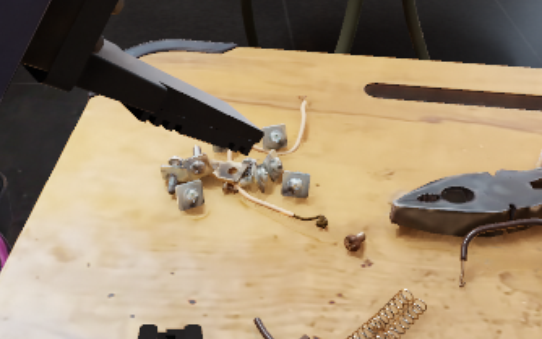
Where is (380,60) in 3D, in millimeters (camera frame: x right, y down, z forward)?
(68, -68, 482)

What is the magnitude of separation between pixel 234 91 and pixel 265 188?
0.300ft

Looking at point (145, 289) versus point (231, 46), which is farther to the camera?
point (231, 46)

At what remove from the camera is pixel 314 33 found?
2.01 m

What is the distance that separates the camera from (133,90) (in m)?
0.15

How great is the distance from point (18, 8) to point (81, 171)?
26.9cm

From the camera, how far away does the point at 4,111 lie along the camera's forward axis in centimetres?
165.1

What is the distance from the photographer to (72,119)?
1638 millimetres

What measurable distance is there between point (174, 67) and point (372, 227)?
176 millimetres

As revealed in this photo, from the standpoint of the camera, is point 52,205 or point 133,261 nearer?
point 133,261

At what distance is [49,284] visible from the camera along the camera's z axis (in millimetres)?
316

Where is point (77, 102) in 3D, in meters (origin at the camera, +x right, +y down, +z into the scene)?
(-0.440, -0.151, 1.691)

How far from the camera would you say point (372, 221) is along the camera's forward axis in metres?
0.36

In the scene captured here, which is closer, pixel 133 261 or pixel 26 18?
pixel 26 18

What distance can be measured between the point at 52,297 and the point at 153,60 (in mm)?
202

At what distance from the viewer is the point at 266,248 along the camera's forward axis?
34.1 cm

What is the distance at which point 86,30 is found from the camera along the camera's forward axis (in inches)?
5.15

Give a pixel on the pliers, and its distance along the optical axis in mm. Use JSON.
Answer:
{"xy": [453, 205], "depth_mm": 348}
